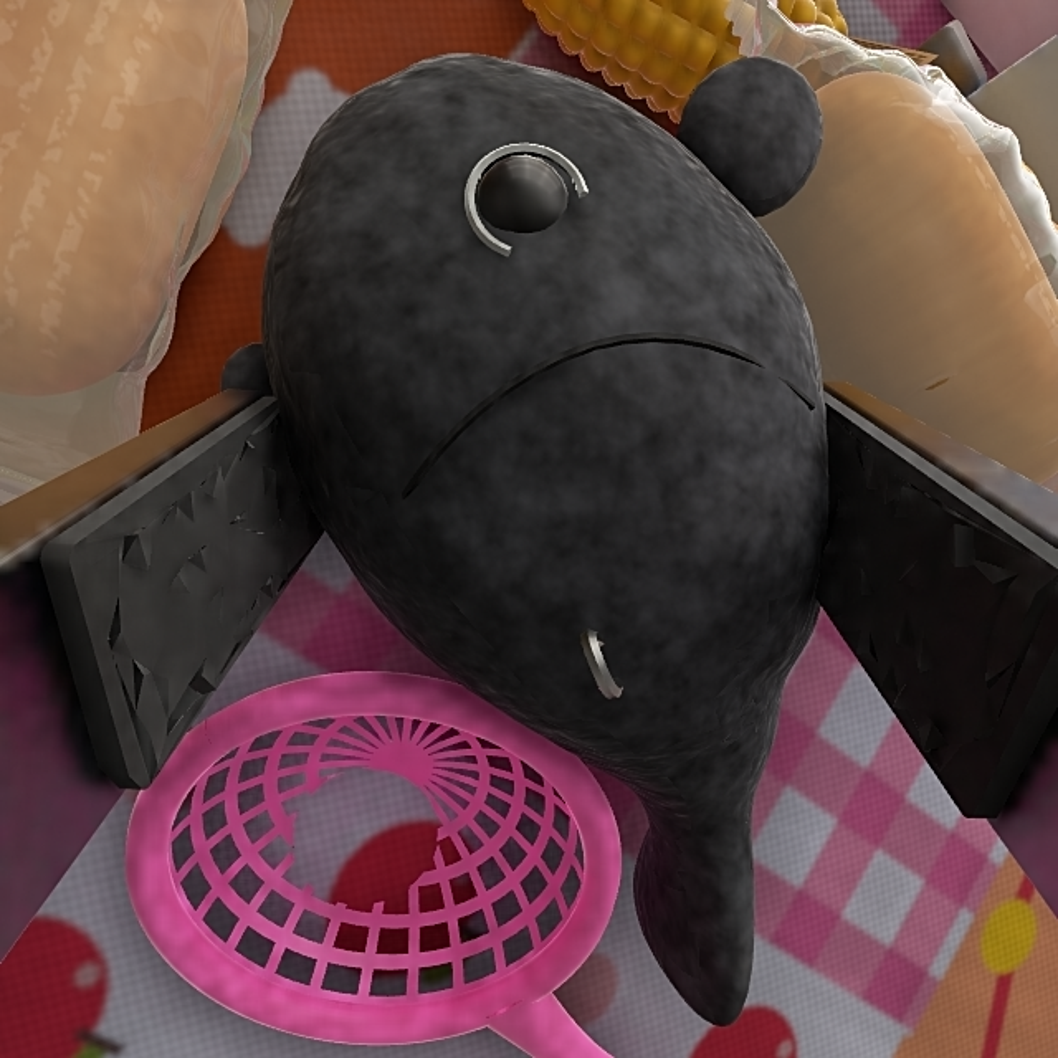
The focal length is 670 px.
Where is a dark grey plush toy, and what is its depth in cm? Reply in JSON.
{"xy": [609, 354], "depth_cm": 6.3}
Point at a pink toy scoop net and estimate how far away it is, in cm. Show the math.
Position in the image: (343, 700)
Endpoints: (127, 840), (619, 875)
Span in pixels = √((619 - 127)² + (875 - 840)²) = 493 px
Physical span ≈ 6.8 cm
Depth = focal length × physical span / span in pixels = 670 × 6.8 / 493 = 9.2 cm
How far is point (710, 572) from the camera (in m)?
0.07
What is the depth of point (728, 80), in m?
0.08
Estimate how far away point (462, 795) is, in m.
0.12
